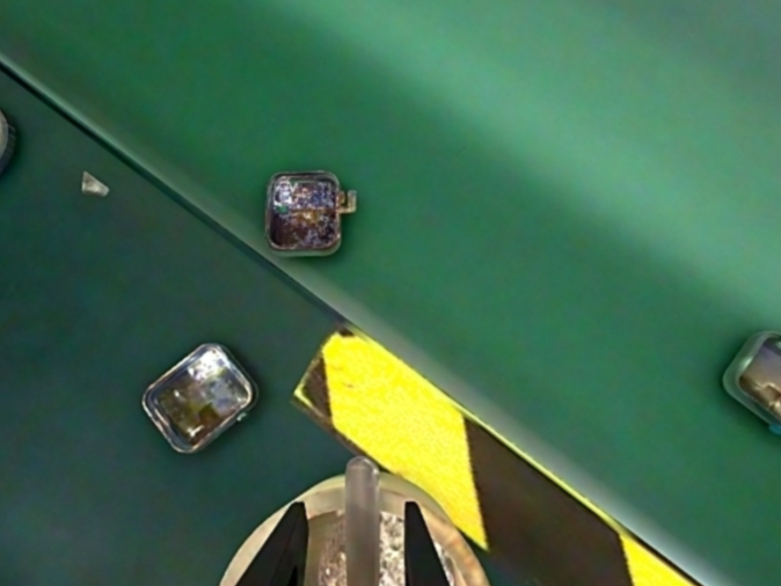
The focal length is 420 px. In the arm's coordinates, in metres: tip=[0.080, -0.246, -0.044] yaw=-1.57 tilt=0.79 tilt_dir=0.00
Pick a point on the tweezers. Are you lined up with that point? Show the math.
Tweezers: pixel (362, 490)
Where the gripper would land if lowered straight down: (358, 507)
Error right in the image ≈ 0.001 m
Error up in the image ≈ 0.005 m
Image right, in the arm's axes = (cos(yaw), sin(yaw)) = (cos(-1.57), sin(-1.57)) = (0.001, -1.000)
Image up, in the arm's axes = (-sin(yaw), cos(yaw)) = (1.000, 0.001)
Move = error right × image right + error up × image up = 0.001 × (0.001, -1.000) + 0.005 × (1.000, 0.001) = (0.005, -0.001) m
Target = tip + move = (0.080, -0.246) + (0.005, -0.001) = (0.085, -0.247) m
Length of the move = √(0.005² + (-0.001)²) = 0.005 m
Lined up (within 0.02 m)? 0.005 < 0.02, so yes
